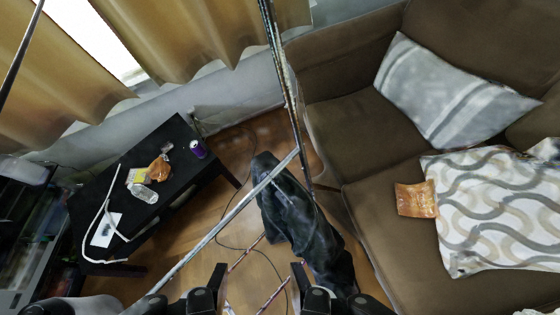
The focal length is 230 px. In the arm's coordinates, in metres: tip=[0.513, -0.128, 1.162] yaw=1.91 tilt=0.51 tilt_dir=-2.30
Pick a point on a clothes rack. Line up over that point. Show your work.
Clothes rack: pixel (265, 1)
Going straight down, the gripper lands at: (323, 283)
Error right in the image: about 0.009 m, ignoring height (the point only appears left of the landing spot because of the viewpoint)
Error up in the image: about 0.377 m
Image right, in the arm's axes = (cos(yaw), sin(yaw)) = (cos(1.91), sin(1.91)) = (-0.333, 0.943)
Image up, in the arm's axes = (-sin(yaw), cos(yaw)) = (-0.943, -0.333)
Move = error right * image right + error up * image up = 0.009 * (-0.333, 0.943) + 0.377 * (-0.943, -0.333) = (-0.359, -0.117) m
Target = tip + move = (0.513, -0.128) + (-0.359, -0.117) = (0.154, -0.245) m
Distance to move = sqrt((-0.359)^2 + (-0.117)^2) = 0.378 m
Lined up before the move (within 0.02 m)? 0.378 >= 0.02, so no
